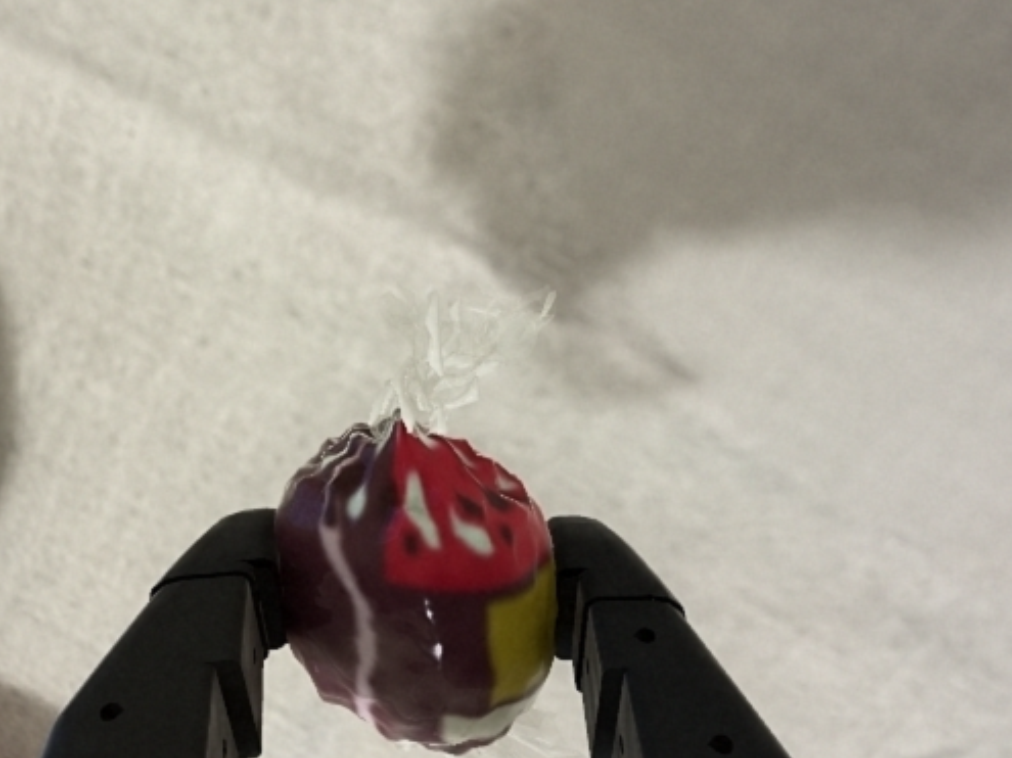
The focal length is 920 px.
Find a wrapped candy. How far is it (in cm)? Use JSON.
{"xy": [467, 579], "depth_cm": 7.3}
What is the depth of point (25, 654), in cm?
17.9
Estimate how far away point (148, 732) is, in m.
0.065
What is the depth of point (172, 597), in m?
0.076
